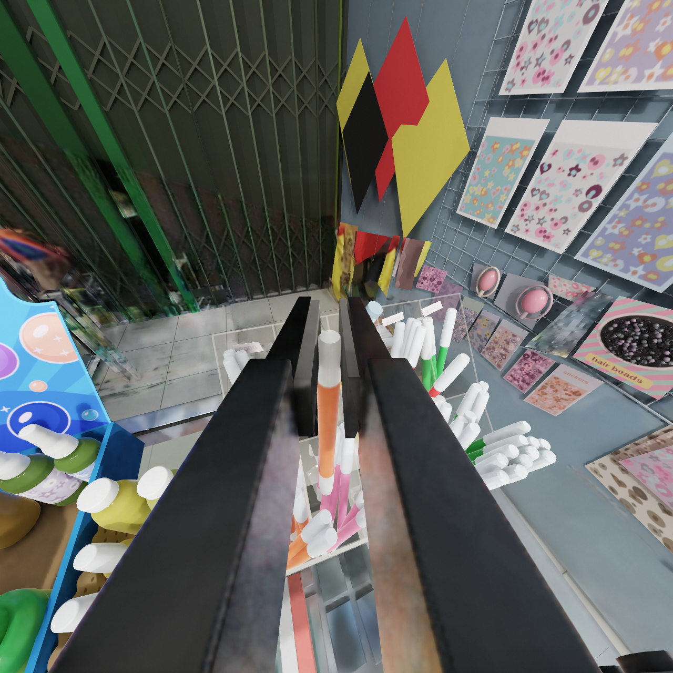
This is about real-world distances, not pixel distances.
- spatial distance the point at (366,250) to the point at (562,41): 123.2 centimeters
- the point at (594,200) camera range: 60.1 centimeters
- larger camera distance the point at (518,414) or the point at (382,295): the point at (382,295)
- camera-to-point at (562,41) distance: 57.6 centimeters
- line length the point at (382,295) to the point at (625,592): 169.6 centimeters
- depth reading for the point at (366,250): 175.9 centimeters
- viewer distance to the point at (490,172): 80.2 centimeters
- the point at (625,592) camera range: 81.2 centimeters
